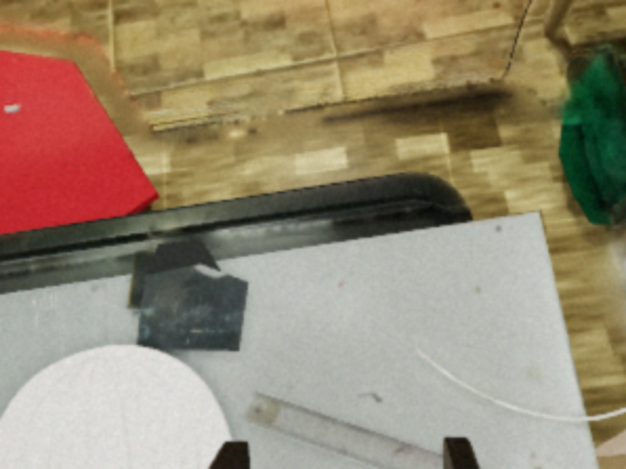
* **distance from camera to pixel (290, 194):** 69 centimetres
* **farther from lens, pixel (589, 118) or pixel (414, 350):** pixel (589, 118)
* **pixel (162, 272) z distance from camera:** 64 centimetres
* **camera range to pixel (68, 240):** 71 centimetres
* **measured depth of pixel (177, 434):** 58 centimetres
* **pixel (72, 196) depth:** 109 centimetres
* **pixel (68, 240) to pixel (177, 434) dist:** 28 centimetres
